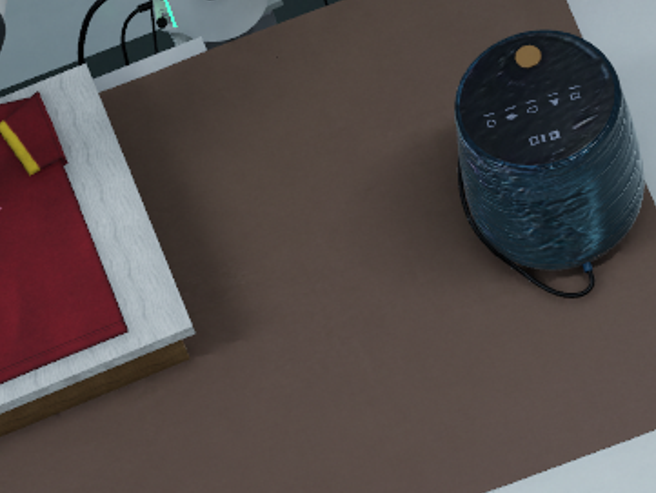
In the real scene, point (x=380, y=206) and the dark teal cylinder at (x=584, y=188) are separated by 1.2 feet, point to point.
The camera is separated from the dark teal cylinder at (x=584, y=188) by 14.6 feet.
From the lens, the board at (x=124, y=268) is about 15.2 feet away.
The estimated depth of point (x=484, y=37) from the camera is 15.9 feet.
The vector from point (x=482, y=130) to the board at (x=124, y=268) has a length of 1.7 feet.
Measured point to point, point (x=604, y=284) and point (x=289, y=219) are 1.4 feet apart.
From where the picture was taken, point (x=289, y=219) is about 15.6 feet away.
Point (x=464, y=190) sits 15.5 feet from the camera.
